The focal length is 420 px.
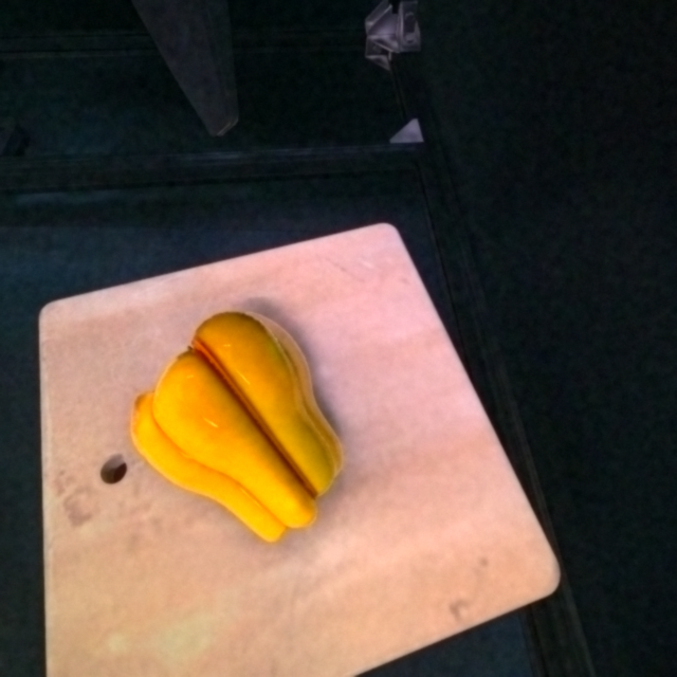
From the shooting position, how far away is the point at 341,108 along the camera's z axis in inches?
15.33

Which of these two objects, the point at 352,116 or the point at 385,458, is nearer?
the point at 385,458

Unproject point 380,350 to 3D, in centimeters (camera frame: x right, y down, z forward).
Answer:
(1.6, 0.5, 16.0)

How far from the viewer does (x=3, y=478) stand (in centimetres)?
23.7

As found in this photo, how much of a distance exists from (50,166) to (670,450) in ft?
1.383

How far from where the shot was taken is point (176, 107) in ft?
1.254

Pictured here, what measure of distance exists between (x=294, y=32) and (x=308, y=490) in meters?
0.457

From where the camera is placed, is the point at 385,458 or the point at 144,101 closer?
the point at 385,458

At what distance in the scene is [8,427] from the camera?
0.820 ft

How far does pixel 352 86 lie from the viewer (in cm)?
40.4

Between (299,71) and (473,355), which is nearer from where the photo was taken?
(473,355)

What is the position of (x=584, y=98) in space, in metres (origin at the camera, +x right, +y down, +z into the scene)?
(0.104, -0.101, 0.177)

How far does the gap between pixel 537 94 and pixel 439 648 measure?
28.2cm

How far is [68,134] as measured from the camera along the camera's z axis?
14.25 inches

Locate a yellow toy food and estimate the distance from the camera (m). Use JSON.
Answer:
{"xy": [182, 427], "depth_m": 0.098}

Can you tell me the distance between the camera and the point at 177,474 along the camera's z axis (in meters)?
0.107

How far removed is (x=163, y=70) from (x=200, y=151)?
0.485 ft

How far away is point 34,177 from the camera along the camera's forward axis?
0.317 meters
